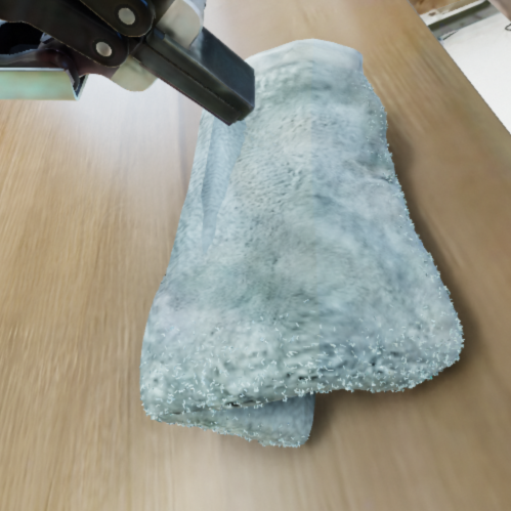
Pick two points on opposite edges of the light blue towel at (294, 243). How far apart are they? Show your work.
Actual span ≈ 9.5 cm
Opposite edges: (155, 293), (405, 204)
Span in the image = √((405 - 155)² + (293 - 204)²) = 265 px
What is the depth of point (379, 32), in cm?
29.5
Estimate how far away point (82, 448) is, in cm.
18.2
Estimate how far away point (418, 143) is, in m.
0.23
